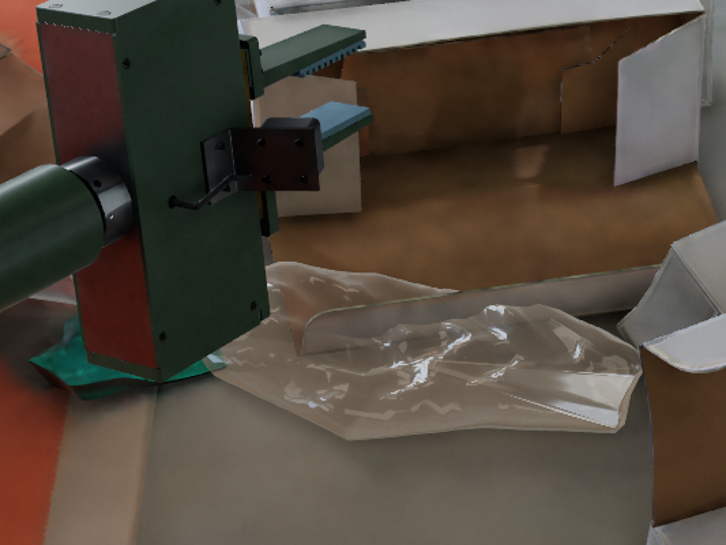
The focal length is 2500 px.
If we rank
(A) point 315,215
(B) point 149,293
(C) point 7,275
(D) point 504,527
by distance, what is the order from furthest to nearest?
1. (A) point 315,215
2. (D) point 504,527
3. (B) point 149,293
4. (C) point 7,275

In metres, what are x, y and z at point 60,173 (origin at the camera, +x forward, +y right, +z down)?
(0.963, -0.116, -0.038)

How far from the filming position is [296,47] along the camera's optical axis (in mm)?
1074

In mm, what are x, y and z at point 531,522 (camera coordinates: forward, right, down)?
(1084, 73, 108)

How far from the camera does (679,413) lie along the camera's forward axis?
101.3 cm

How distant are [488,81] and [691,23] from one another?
106mm

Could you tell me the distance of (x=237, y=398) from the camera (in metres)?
1.132

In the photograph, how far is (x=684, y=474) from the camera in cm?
102.7

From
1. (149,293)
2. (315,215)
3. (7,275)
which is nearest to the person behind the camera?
(7,275)

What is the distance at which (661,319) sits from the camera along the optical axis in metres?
1.103

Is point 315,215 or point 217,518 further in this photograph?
point 315,215

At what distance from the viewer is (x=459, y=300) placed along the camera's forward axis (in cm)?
114.0

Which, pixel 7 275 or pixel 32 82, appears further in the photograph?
pixel 32 82

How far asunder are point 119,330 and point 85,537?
10.9 centimetres

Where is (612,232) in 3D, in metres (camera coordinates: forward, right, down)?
(1.206, 0.120, -0.019)

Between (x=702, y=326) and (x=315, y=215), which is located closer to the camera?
(x=702, y=326)

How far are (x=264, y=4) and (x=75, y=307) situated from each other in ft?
0.558

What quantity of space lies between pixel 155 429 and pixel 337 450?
3.22 inches

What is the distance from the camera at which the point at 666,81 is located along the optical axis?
3.929 feet

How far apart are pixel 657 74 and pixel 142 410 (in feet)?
0.963

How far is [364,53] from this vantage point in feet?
3.946

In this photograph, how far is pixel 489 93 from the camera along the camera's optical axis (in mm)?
1235

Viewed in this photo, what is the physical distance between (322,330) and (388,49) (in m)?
0.153
